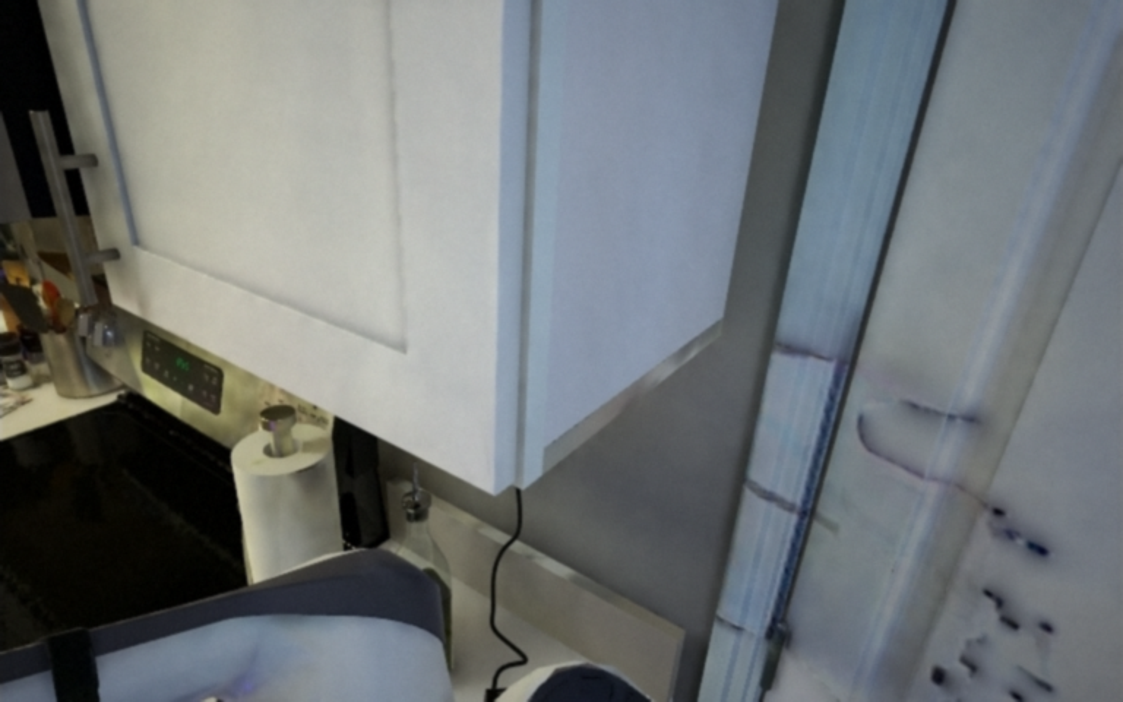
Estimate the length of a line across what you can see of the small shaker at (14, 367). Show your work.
True size ≈ 12.7 cm
Endpoints: (4, 332), (22, 390)
Size in pixels = √((22 − 4)² + (390 − 332)²) = 61 px
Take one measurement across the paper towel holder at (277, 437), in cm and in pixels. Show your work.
True size ≈ 5.7 cm
Endpoints: (277, 405), (277, 457)
Size in pixels = 457 − 405 = 52 px
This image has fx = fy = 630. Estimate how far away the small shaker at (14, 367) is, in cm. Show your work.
Depth = focal length × true size / size in pixels = 630 × 12.7 / 61 = 131.2 cm
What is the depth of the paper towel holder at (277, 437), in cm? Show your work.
Depth = focal length × true size / size in pixels = 630 × 5.7 / 52 = 69.1 cm
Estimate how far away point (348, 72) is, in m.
0.323
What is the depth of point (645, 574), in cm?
76.1
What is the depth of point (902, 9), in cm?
43.8
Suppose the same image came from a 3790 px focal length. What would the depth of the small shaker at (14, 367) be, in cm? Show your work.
Depth = focal length × true size / size in pixels = 3790 × 12.7 / 61 = 789.1 cm
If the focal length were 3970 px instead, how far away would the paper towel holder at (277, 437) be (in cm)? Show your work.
Depth = focal length × true size / size in pixels = 3970 × 5.7 / 52 = 435.2 cm
